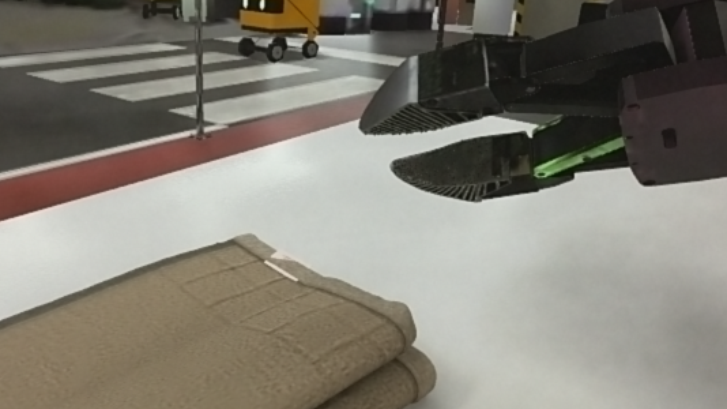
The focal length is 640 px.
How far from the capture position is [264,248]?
421 millimetres

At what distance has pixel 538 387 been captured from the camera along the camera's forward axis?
0.37m

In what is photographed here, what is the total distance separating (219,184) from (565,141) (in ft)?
1.26

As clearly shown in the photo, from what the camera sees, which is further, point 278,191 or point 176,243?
point 278,191

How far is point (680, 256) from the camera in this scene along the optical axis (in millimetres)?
563

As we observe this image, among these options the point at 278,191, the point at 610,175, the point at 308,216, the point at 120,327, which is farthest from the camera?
the point at 610,175

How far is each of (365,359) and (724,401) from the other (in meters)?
0.21

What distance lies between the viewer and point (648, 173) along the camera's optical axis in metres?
0.32

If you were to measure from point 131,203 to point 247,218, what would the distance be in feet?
0.36

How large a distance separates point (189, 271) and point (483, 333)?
190 mm

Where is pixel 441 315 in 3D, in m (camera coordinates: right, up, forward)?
(0.051, -0.074, 0.436)

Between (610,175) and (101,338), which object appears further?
(610,175)

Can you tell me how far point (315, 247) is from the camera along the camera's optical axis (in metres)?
0.52

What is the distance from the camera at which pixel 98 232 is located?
506 millimetres

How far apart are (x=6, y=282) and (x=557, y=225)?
1.512 ft

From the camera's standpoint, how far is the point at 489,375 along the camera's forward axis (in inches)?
14.89

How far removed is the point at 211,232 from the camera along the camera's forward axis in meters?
0.53

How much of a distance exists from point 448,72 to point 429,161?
87mm

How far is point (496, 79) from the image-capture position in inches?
11.16

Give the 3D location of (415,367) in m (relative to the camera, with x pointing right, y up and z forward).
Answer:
(0.027, -0.085, 0.342)

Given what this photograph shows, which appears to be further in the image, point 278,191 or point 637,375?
point 278,191

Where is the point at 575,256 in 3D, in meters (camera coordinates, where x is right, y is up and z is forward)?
(0.172, -0.043, 0.545)

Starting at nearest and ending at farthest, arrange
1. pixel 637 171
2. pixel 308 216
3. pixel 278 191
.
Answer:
pixel 637 171
pixel 308 216
pixel 278 191
